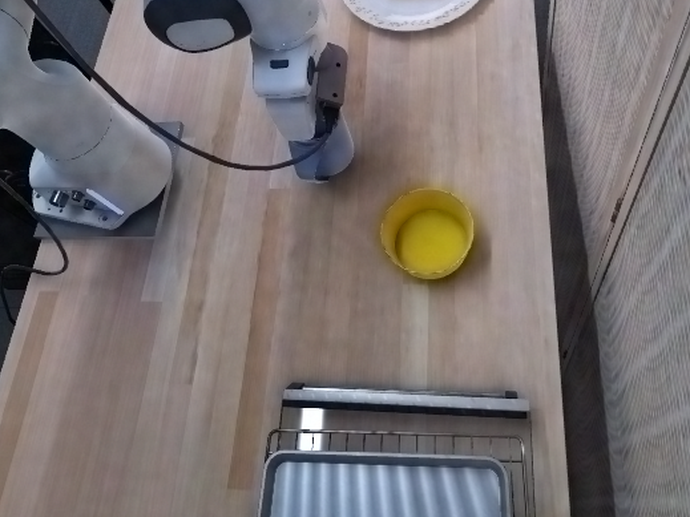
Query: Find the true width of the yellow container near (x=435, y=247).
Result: 11.9cm.
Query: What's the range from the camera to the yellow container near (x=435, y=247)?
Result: 86.5cm.
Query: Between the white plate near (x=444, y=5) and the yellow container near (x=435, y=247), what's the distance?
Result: 41.5cm.
